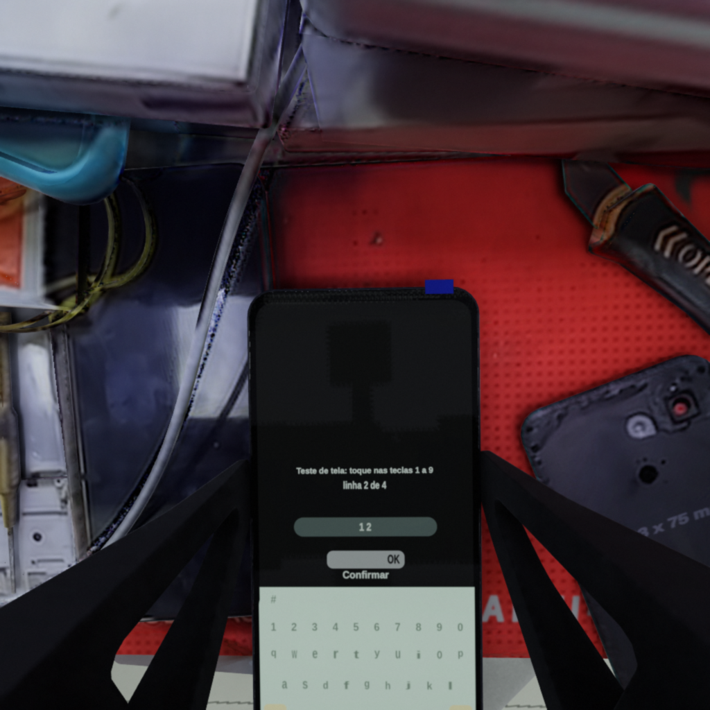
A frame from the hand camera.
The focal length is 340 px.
In the real scene, the black phone at column 376, row 565 and the spot at column 70, row 347 are separated by 133 millimeters, point to point.
Looking through the camera, the black phone at column 376, row 565 is about 109 millimeters away.
From the viewpoint of this photo, the thin yellowish-green strand at column 105, row 263 is 119 millimeters away.
